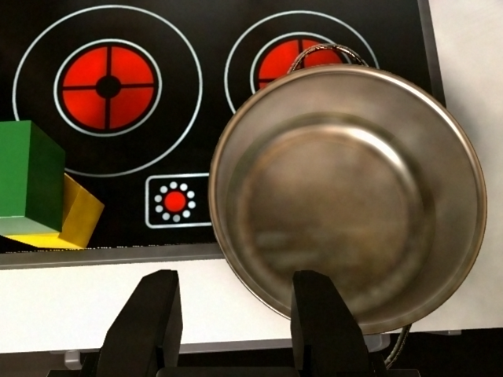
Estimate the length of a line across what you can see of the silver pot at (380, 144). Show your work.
Real span ≈ 12.0 cm
Edge pixels: (234, 114), (461, 285)
Apparent span = √((461 − 234)² + (285 − 114)²) = 284 px
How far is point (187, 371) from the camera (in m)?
0.09
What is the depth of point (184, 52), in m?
0.28
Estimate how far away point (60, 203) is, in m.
0.21
